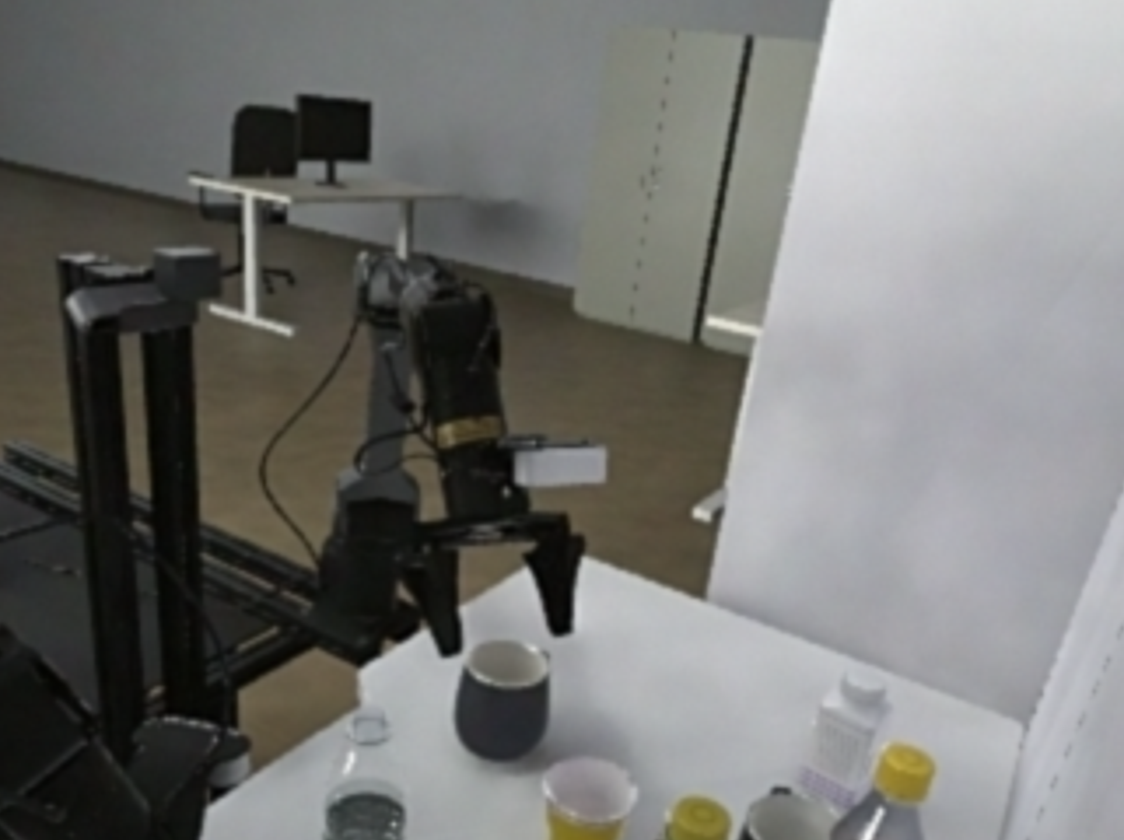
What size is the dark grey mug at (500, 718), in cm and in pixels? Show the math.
Real size ≈ 11.8 cm
Endpoints: (500, 640), (500, 763)
Size in pixels = 763 − 640 = 123 px
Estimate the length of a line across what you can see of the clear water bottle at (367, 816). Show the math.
Real size ≈ 6.0 cm
Endpoints: (322, 815), (408, 818)
Size in pixels = √((408 − 322)² + (818 − 815)²) = 86 px
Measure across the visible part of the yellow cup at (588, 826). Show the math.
Real size ≈ 6.1 cm
Endpoints: (547, 826), (625, 826)
Size in pixels = 625 − 547 = 78 px
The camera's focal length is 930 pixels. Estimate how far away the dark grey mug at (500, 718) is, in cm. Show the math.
Distance from the camera = focal length × real size / size in pixels = 930 × 11.8 / 123 = 89.2 cm
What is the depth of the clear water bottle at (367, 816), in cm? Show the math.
Distance from the camera = focal length × real size / size in pixels = 930 × 6.0 / 86 = 64.9 cm
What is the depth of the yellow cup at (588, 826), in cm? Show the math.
Distance from the camera = focal length × real size / size in pixels = 930 × 6.1 / 78 = 72.7 cm
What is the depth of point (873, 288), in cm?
104.8
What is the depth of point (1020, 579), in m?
1.013
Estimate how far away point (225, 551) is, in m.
1.295
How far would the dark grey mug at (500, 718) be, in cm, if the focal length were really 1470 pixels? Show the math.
Distance from the camera = focal length × real size / size in pixels = 1470 × 11.8 / 123 = 141.0 cm
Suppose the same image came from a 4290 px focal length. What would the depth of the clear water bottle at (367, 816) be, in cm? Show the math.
Distance from the camera = focal length × real size / size in pixels = 4290 × 6.0 / 86 = 299.3 cm
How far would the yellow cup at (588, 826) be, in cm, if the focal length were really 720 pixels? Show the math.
Distance from the camera = focal length × real size / size in pixels = 720 × 6.1 / 78 = 56.3 cm
